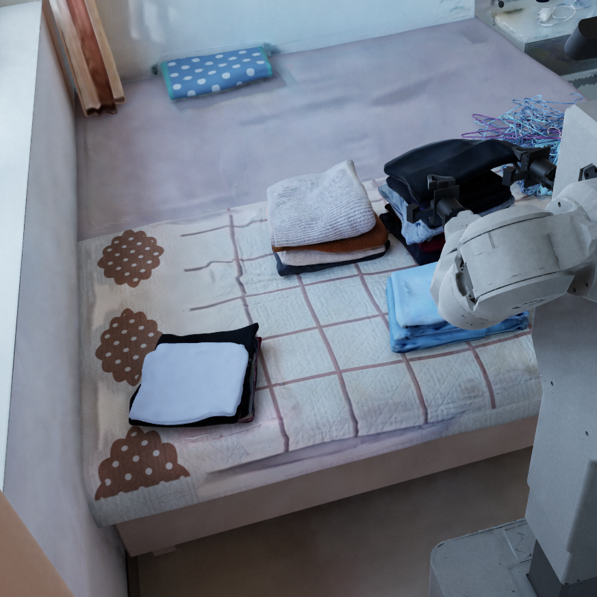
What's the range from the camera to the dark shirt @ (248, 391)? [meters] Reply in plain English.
The dark shirt @ (248, 391) is at a depth of 1.67 m.
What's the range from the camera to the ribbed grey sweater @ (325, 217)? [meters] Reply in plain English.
The ribbed grey sweater @ (325, 217) is at a depth of 1.95 m.
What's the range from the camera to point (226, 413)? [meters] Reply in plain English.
Point (226, 413) is at a depth of 1.60 m.
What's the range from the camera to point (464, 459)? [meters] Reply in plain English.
Point (464, 459) is at a depth of 1.97 m.
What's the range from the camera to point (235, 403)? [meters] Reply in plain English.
Point (235, 403) is at a depth of 1.61 m.
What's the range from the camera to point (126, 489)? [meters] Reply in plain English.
Point (126, 489) is at a depth of 1.59 m.
